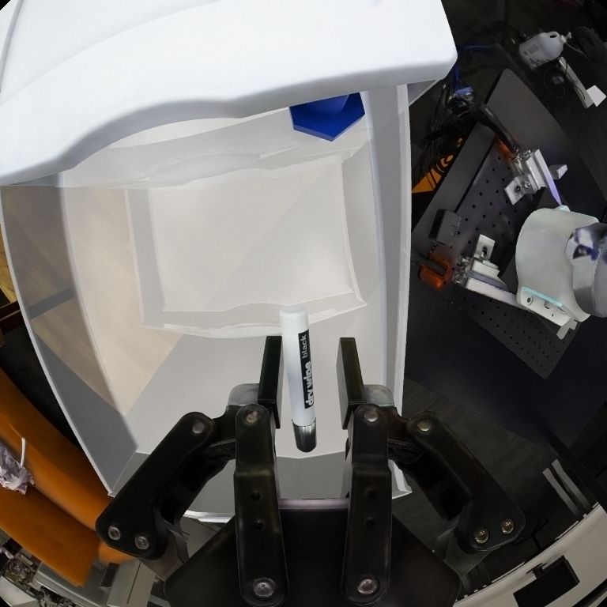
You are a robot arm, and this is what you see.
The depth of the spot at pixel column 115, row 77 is eight centimetres.
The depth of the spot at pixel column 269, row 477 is seven centimetres.
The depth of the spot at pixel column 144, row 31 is seven centimetres.
